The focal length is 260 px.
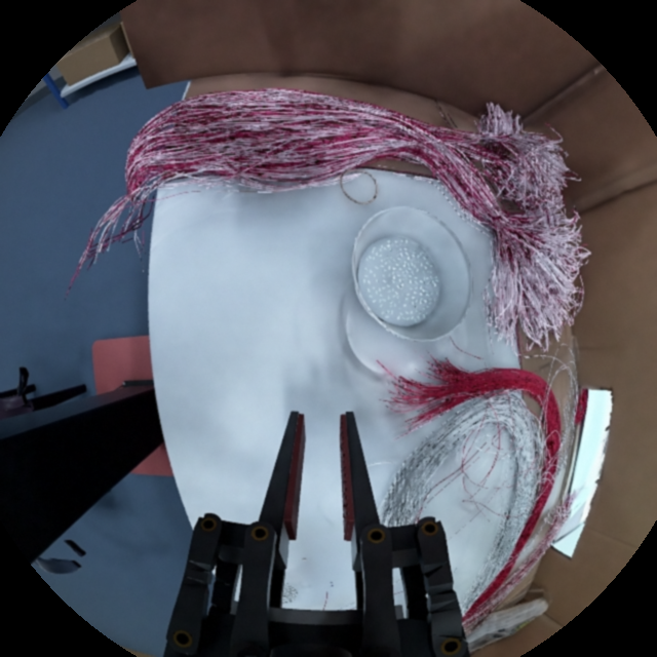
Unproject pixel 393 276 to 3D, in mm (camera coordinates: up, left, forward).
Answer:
(50, -63, 244)

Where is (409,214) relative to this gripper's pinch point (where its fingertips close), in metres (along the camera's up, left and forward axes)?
(0.167, -0.080, 0.077)

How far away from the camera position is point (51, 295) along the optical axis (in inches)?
24.58

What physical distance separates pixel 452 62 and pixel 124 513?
1560mm

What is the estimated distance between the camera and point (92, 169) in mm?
676

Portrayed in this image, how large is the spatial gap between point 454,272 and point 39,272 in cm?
142.9

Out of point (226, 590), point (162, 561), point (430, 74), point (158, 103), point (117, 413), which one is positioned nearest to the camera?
point (226, 590)

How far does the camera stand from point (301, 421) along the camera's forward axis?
13.8 centimetres

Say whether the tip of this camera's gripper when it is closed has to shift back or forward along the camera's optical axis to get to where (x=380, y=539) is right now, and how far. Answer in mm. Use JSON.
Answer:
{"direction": "back", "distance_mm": 79}

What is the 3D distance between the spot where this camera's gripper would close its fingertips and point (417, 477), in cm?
16.9

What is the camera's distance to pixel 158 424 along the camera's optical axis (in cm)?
56.3

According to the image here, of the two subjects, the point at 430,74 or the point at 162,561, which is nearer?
the point at 430,74

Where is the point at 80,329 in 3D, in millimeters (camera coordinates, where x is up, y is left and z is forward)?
(-2, 910, 656)

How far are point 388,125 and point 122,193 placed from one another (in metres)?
1.04

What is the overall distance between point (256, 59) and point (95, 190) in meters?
1.01

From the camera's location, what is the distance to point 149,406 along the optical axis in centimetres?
53.3

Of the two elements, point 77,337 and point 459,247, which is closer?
point 459,247

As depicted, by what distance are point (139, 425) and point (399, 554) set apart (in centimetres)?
62.2

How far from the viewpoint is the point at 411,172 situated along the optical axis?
0.27 metres

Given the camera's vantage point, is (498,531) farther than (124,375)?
No

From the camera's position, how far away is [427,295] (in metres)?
0.25

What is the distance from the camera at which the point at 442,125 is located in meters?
0.30

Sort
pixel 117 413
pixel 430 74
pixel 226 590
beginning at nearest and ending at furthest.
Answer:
pixel 226 590
pixel 430 74
pixel 117 413

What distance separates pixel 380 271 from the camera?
0.794 feet

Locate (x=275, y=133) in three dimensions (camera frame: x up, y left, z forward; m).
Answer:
(0.209, 0.057, 0.224)

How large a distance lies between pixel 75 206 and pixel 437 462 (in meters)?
1.44

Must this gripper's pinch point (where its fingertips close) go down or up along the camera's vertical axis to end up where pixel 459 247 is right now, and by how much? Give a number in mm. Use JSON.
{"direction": "up", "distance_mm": 139}
